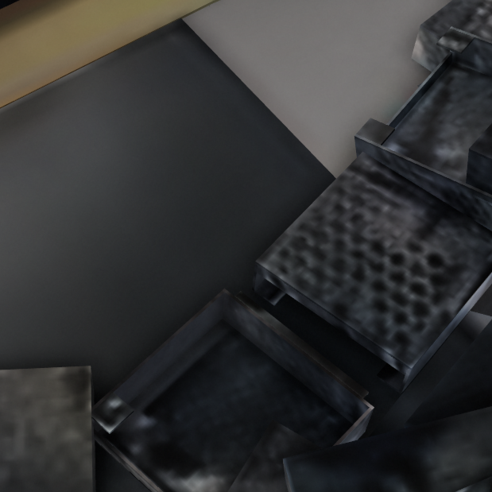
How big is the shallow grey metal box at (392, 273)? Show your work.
Physical span ~ 4.3 cm
Edge pixels: (303, 212), (460, 321)
Span in pixels = sqrt((460 - 303)**2 + (321 - 212)**2) = 191 px
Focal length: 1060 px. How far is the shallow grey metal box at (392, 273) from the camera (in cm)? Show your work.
Distance = focal length * physical span / span in pixels = 1060 * 4.3 / 191 = 23.9 cm
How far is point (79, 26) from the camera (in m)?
0.291
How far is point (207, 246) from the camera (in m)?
0.254
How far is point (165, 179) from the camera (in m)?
0.264
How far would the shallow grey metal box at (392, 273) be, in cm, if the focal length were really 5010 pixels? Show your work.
Distance = focal length * physical span / span in pixels = 5010 * 4.3 / 191 = 112.8 cm
